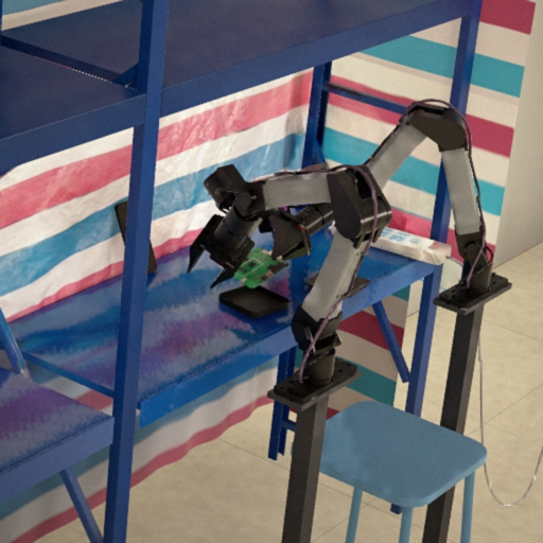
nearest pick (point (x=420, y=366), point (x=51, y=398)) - point (x=51, y=398)
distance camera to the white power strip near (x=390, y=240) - 14 feet
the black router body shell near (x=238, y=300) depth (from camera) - 13 feet
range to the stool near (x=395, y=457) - 13 feet
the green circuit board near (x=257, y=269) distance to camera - 13 feet
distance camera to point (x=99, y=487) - 14 feet
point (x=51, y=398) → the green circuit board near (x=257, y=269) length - 2 feet
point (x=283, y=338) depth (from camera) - 13 feet
